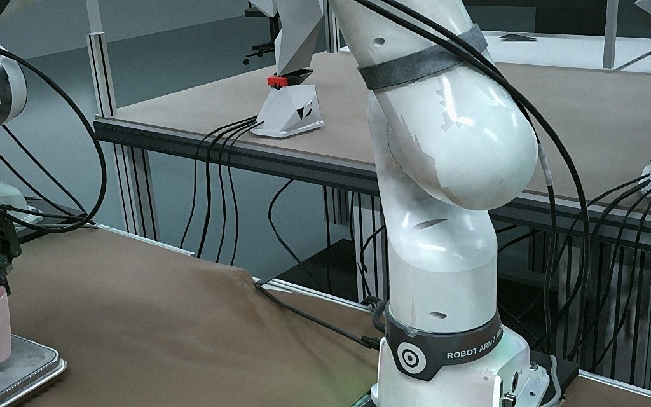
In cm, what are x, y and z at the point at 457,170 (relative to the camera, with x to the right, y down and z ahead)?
(10.9, -2.7, 65.4)

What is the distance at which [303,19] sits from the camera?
2.07m

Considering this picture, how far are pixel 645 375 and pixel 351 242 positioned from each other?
1237 millimetres

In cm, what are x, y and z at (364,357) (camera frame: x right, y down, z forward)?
(5.1, 20.2, 103.9)

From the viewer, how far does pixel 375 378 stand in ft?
3.25

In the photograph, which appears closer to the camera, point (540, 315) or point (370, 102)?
point (370, 102)

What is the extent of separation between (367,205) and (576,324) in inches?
22.15

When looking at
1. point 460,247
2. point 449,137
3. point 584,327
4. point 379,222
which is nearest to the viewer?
point 449,137

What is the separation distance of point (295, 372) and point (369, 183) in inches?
34.81

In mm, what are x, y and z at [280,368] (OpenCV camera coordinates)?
(-59, 213, 1027)

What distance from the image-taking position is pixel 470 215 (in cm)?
79.8

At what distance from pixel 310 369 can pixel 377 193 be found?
0.87m

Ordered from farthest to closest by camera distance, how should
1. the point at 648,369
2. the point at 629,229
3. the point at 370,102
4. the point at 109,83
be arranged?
the point at 109,83
the point at 648,369
the point at 629,229
the point at 370,102

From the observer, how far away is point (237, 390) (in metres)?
0.98

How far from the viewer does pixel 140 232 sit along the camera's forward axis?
2587 millimetres

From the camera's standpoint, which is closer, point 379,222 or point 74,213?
point 74,213

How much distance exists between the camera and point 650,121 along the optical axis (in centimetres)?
204.4

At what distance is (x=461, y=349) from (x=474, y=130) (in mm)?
250

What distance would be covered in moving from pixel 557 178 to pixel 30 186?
106.4 cm

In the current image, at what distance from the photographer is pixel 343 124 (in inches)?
86.89

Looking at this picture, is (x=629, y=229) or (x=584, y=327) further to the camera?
(x=584, y=327)

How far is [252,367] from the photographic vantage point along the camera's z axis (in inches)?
40.64

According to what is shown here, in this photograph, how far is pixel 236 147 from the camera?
2093 mm
